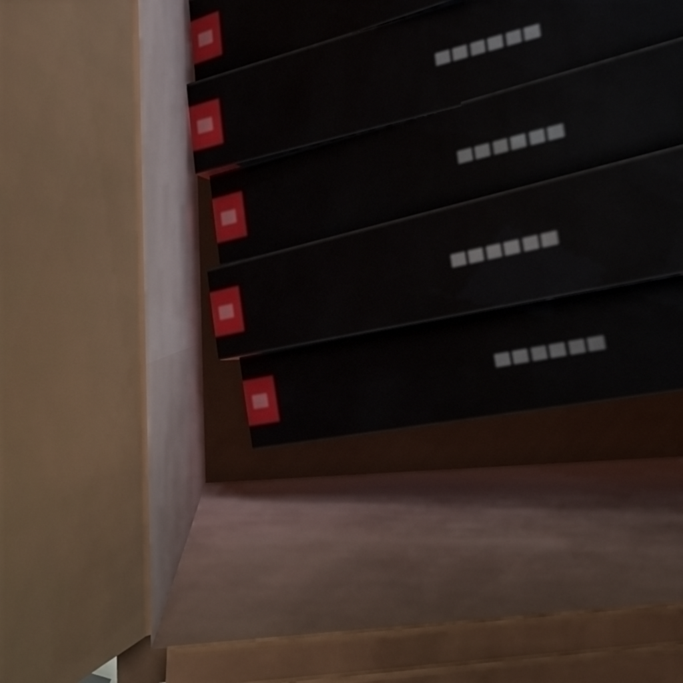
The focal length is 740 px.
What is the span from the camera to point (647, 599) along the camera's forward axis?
0.106 metres

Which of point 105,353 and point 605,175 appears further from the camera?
point 605,175

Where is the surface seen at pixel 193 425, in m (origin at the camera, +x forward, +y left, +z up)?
(0.203, 0.041, -0.023)

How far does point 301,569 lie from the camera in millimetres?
132

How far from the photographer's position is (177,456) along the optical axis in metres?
0.146

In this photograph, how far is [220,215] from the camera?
8.70 inches

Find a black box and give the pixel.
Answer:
[371,286]

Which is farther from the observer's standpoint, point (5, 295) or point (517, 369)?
point (517, 369)

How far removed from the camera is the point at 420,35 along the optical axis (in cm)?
19.4

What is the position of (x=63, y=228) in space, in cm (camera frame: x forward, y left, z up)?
(8.0, 3.0, 1.2)

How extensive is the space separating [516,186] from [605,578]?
0.327 feet

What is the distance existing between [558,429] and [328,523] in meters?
0.150

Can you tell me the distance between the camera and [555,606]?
0.342 ft

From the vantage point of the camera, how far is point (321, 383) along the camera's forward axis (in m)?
0.208

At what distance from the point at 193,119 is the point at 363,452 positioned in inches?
5.42

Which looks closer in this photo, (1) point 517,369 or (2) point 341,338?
(1) point 517,369

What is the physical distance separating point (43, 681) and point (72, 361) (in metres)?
0.032

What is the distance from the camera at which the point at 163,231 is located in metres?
0.129
